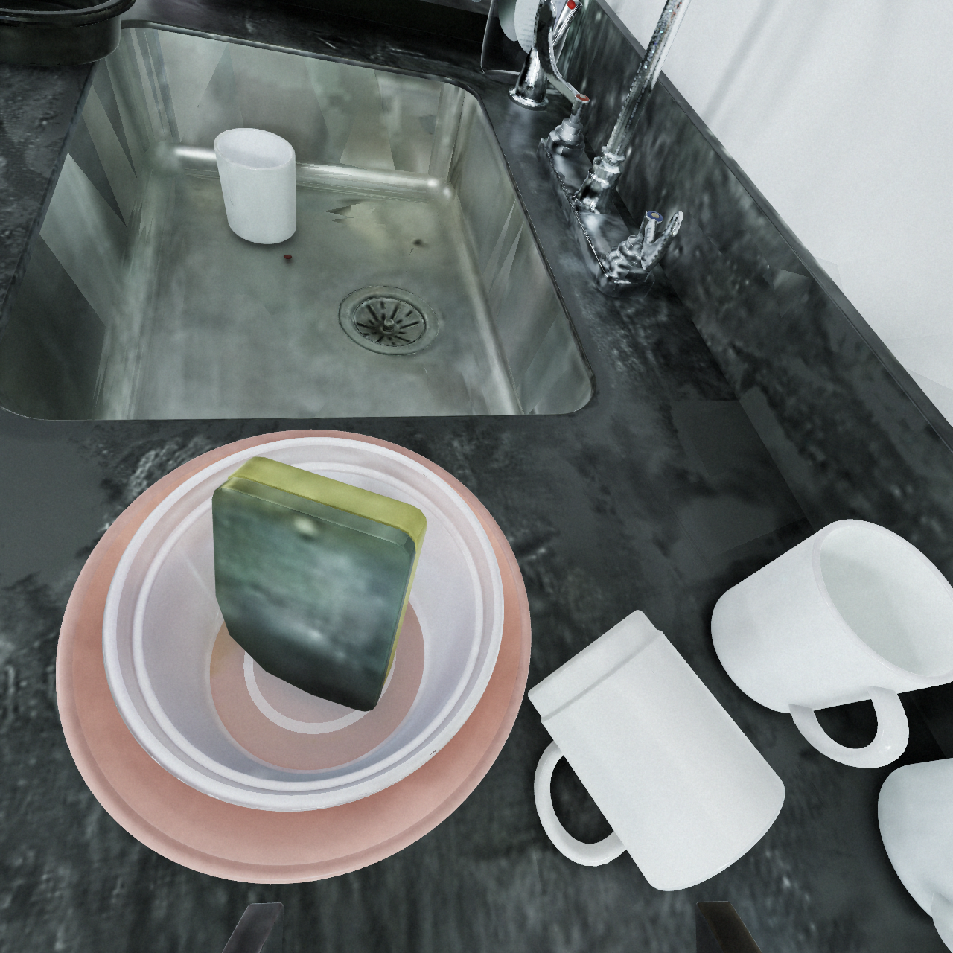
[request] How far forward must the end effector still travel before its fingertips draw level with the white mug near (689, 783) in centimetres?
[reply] 7.9
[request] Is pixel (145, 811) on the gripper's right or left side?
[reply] left
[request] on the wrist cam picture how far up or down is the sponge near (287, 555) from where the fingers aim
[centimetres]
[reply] up by 7.6
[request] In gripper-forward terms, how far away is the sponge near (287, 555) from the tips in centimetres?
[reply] 4.6
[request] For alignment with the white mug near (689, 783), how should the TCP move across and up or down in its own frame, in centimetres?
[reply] right by 7.7 and down by 1.2
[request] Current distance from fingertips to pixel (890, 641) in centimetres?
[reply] 26.3
